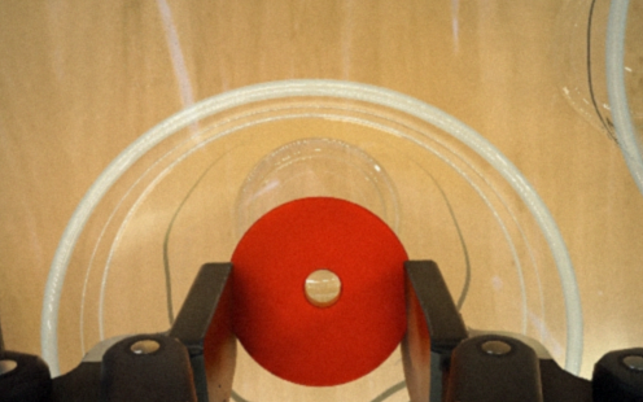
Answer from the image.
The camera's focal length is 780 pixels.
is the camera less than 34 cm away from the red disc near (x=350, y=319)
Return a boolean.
True
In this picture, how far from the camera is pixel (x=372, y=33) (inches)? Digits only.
9.1
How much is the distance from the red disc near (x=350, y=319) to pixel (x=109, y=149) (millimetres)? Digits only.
119
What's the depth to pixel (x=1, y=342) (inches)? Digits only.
9.8
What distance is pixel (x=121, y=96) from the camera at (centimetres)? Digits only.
23.4
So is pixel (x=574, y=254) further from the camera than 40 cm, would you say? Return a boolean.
False
